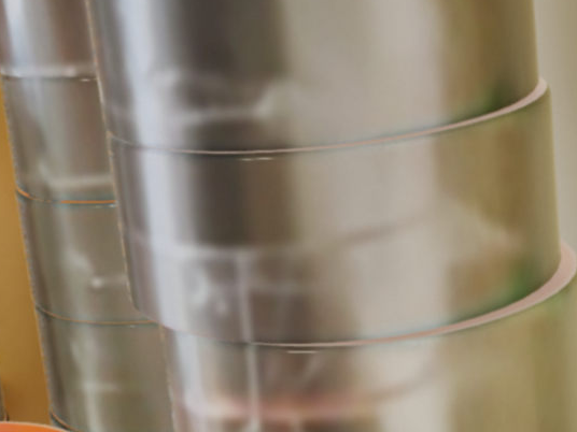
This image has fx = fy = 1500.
Of the pair pixel (106, 297) and pixel (470, 198), the one farther out is pixel (106, 297).
The distance from the camera to pixel (336, 76) comes out to 38.5 centimeters.
The distance of pixel (106, 297) from pixel (501, 149) is about 25.7 centimeters.
The straight-line distance between pixel (503, 364) and pixel (98, 61) is 14.3 centimeters.
The distance from the camera to pixel (414, 16) comes out to 38.6 centimeters.
Pixel (501, 149) appears at a camera distance of 40.4 centimeters.
The estimated depth of pixel (98, 61) from the camera is 42.9 centimeters.
